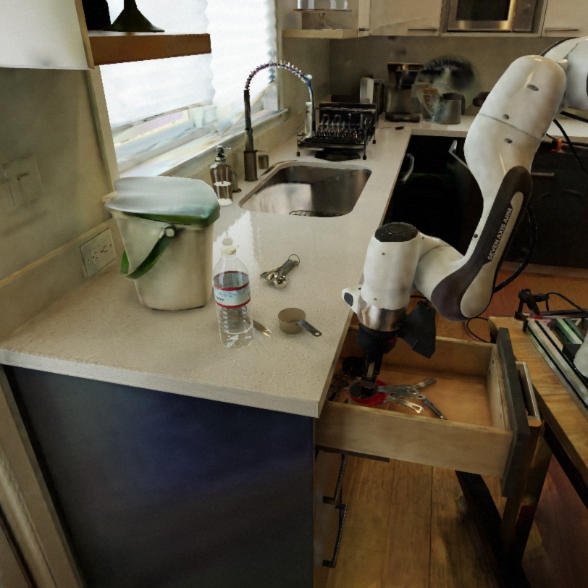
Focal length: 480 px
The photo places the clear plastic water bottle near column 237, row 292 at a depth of 84 cm.
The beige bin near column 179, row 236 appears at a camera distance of 94 cm.
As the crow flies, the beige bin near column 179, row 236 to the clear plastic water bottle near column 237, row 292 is 19 cm.
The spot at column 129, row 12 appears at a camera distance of 88 cm.
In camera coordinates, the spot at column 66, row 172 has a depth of 108 cm.
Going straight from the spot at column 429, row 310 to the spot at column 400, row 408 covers 22 cm.
